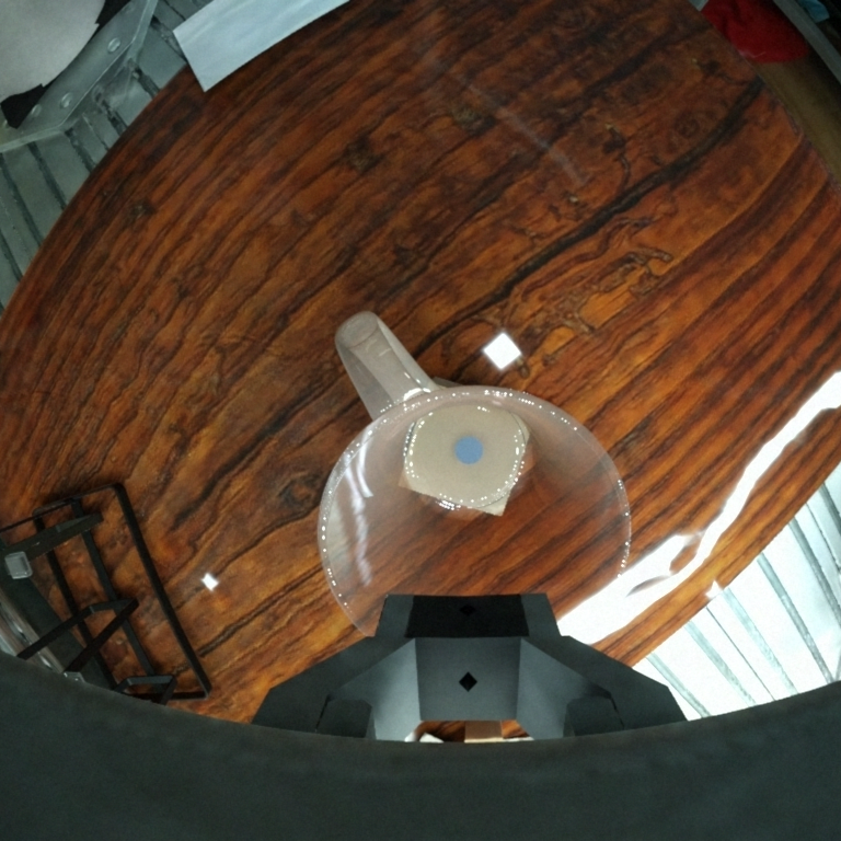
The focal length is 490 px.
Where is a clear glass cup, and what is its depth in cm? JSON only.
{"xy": [451, 520], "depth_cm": 25.2}
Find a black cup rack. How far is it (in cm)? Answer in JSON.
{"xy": [36, 541], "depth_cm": 28.9}
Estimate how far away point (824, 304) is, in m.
0.311
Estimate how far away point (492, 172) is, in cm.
29.6
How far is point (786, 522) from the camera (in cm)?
33.6
